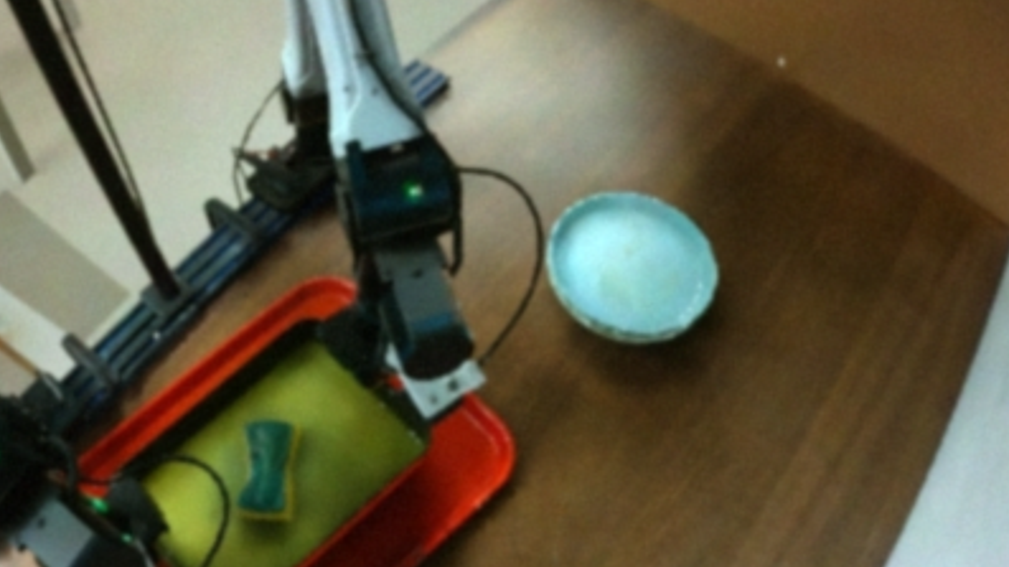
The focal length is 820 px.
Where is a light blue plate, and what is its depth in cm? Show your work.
Location: (598, 240)
Edge pixels: (574, 205), (691, 322)
Size in the image = √((691 − 574)² + (322 − 205)²) = 165 px
Physical size ≈ 18.4 cm
Depth = focal length × physical size / size in the image = 820 × 18.4 / 165 = 91.4 cm
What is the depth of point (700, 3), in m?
1.059
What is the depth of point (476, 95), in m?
1.001
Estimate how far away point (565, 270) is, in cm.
86.4
